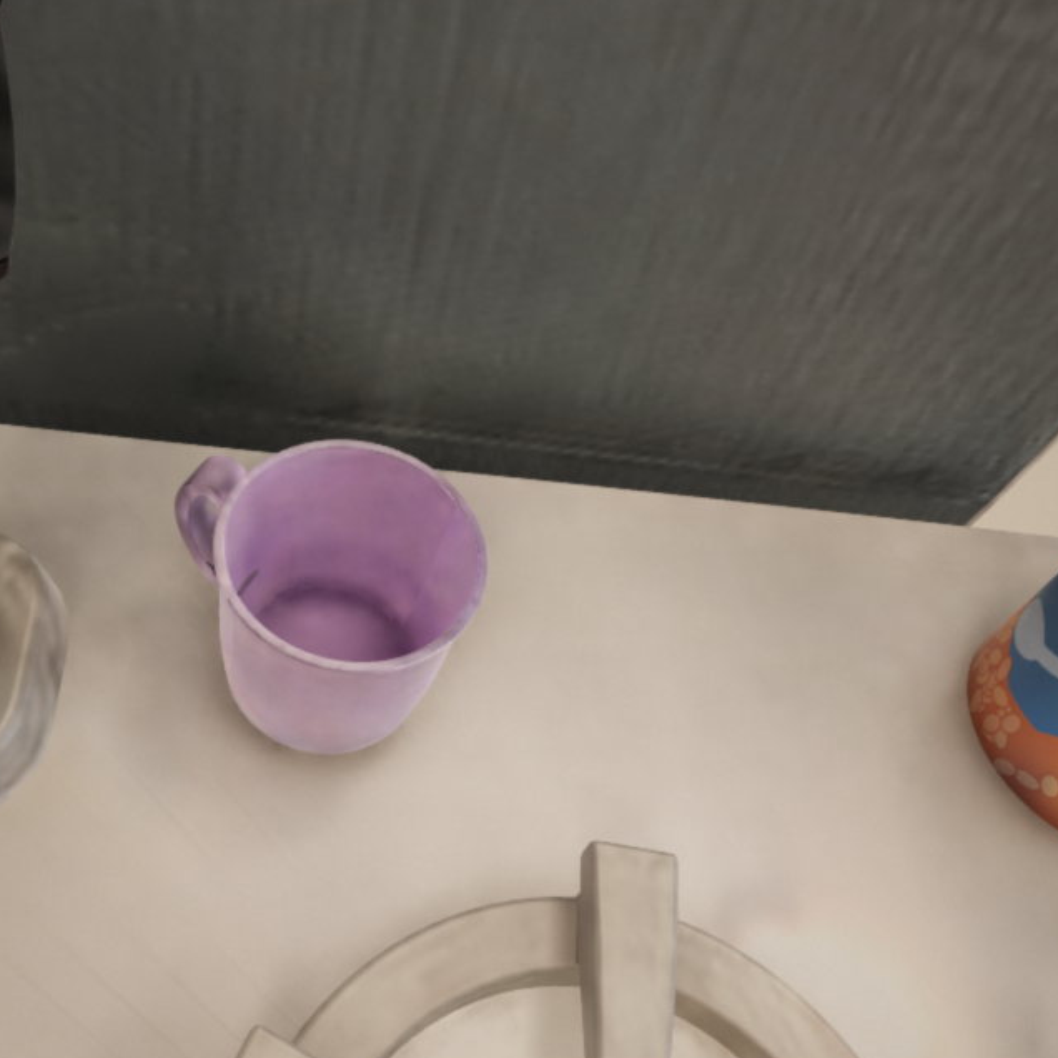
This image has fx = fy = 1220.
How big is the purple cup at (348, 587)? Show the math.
Physical span ≈ 5.9 cm
Edge pixels: (302, 444), (394, 728)
Span in the image = sqrt((394 - 302)^2 + (728 - 444)^2) = 299 px
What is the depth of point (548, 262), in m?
0.323
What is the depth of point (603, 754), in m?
0.267
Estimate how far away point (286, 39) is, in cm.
26.6
